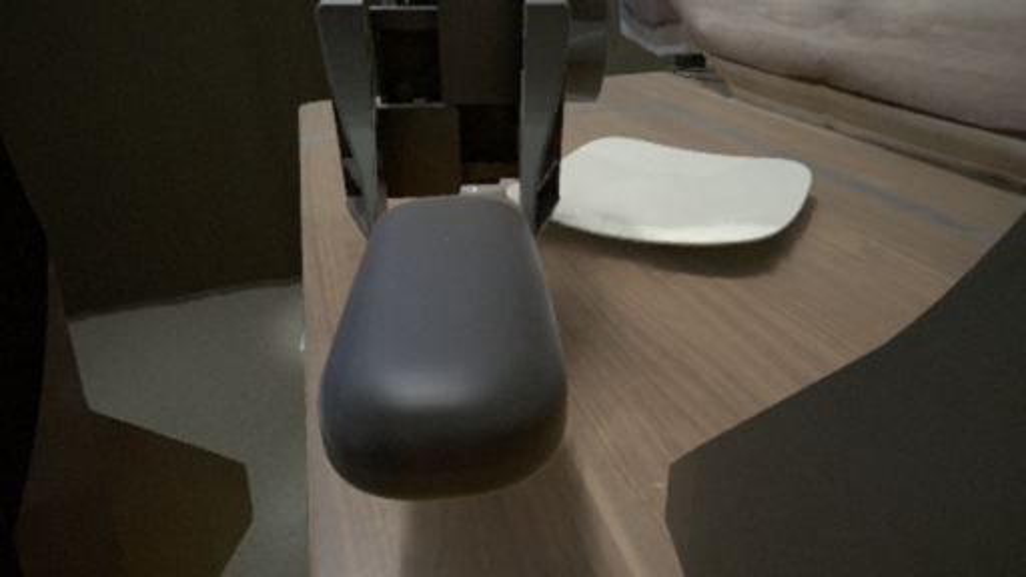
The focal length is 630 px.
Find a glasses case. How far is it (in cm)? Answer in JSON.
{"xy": [449, 275], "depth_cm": 19.6}
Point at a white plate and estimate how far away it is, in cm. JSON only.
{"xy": [684, 193], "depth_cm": 52.9}
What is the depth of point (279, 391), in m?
1.731
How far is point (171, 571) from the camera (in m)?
0.086
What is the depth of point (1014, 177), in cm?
51.3
